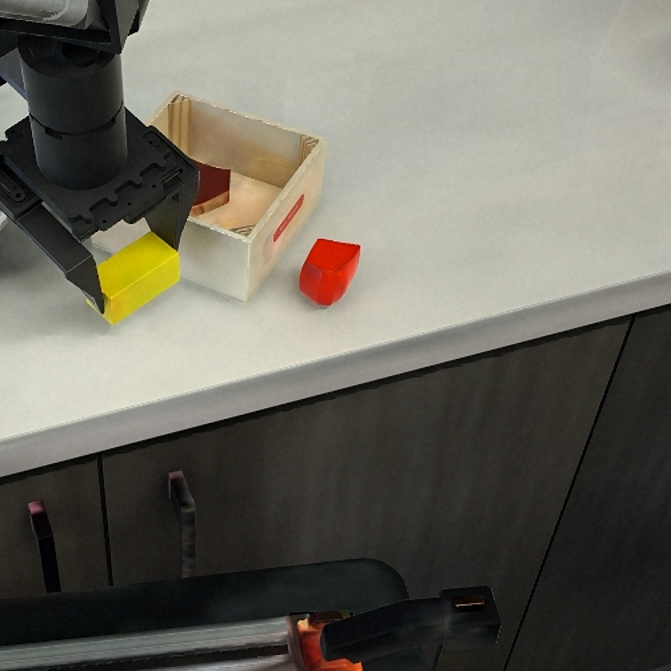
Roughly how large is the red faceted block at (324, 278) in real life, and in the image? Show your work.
True size ≈ 4.6 cm
Edges: (313, 301), (342, 242)
Size in the image = √((342 - 313)² + (301 - 242)²) = 66 px
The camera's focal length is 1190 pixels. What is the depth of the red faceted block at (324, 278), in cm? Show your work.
Depth = focal length · true size / size in the image = 1190 · 4.6 / 66 = 82.9 cm
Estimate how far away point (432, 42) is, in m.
1.10
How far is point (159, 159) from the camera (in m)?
0.74
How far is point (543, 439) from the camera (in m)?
1.01
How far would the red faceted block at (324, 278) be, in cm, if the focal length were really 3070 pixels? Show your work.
Depth = focal length · true size / size in the image = 3070 · 4.6 / 66 = 214.0 cm
